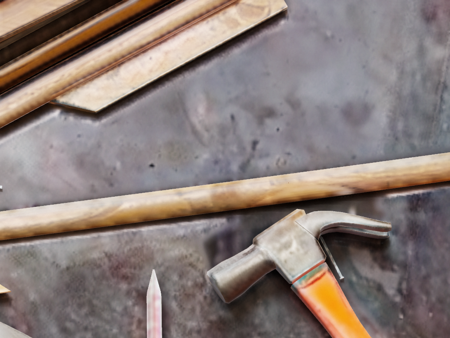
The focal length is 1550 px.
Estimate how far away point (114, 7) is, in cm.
100.4
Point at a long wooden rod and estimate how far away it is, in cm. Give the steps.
Pixel: (194, 195)
Edge pixels: (223, 182), (226, 210)
Span in pixels = √((226 − 223)² + (210 − 182)²) = 28 px
Actual span ≈ 1.8 cm
Depth = focal length × actual span / span in pixels = 1550 × 1.8 / 28 = 99.6 cm
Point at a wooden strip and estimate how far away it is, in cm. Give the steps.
Pixel: (143, 67)
Edge pixels: (160, 41), (175, 69)
Span in pixels = √((175 − 160)² + (69 − 41)²) = 32 px
Actual span ≈ 2.2 cm
Depth = focal length × actual span / span in pixels = 1550 × 2.2 / 32 = 106.6 cm
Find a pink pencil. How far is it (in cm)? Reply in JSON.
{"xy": [154, 306], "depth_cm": 93.8}
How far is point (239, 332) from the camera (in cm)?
94.4
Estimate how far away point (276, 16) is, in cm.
101.3
